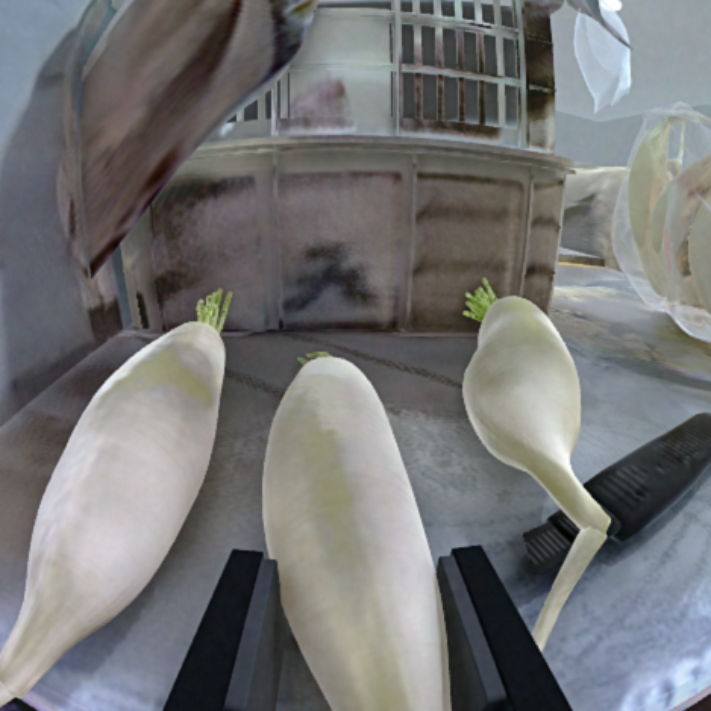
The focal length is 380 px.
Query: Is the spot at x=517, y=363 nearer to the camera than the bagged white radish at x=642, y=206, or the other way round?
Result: The spot at x=517, y=363
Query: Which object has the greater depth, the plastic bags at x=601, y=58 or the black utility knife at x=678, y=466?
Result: The plastic bags
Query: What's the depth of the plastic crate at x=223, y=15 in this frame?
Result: 6.5 in
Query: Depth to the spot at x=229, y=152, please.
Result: 9.6 in
